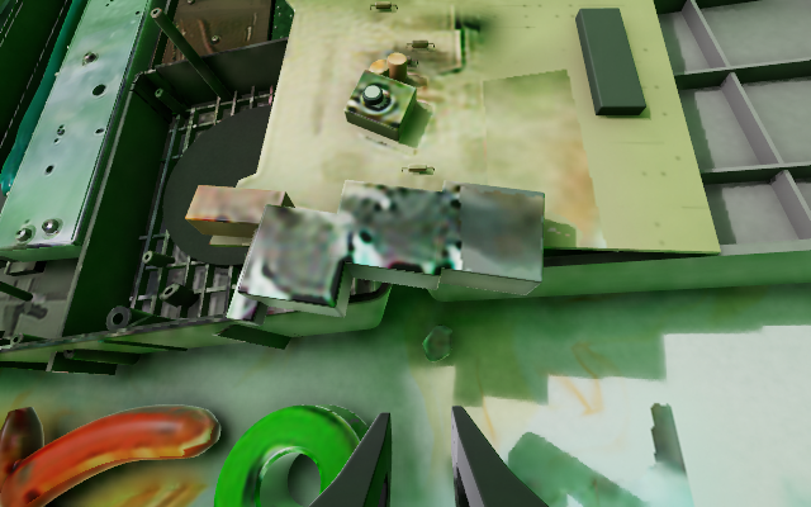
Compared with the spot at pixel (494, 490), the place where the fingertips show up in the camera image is higher.
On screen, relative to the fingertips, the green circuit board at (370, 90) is higher.
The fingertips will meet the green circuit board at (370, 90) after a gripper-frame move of 1.5 cm to the left, 9.3 cm up and 2.5 cm forward.
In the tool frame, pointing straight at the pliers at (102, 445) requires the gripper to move down.
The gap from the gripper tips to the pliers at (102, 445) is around 12.0 cm.
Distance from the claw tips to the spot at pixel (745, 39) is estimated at 22.0 cm.
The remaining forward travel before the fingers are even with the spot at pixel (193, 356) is 4.8 cm.
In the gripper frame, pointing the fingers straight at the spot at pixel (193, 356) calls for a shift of 9.8 cm to the left and 1.1 cm down.
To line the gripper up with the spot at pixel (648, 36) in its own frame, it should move 7.2 cm to the right and 11.1 cm up.
